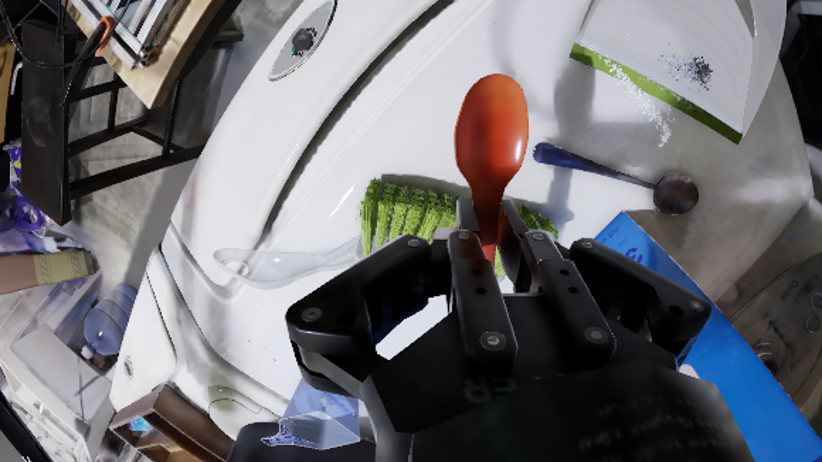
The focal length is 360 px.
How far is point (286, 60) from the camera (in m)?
0.275
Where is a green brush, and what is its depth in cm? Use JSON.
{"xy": [260, 265], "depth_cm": 29.3}
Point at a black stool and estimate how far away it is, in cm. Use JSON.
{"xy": [43, 129], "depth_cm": 43.5}
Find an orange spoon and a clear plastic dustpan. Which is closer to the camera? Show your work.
Orange spoon: pixel (479, 150), depth ≈ 15.9 cm
Clear plastic dustpan: pixel (645, 4), depth ≈ 20.7 cm
Depths: 15.9 < 20.7
Answer: orange spoon
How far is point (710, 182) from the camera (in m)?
0.270
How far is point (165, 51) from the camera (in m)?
0.321
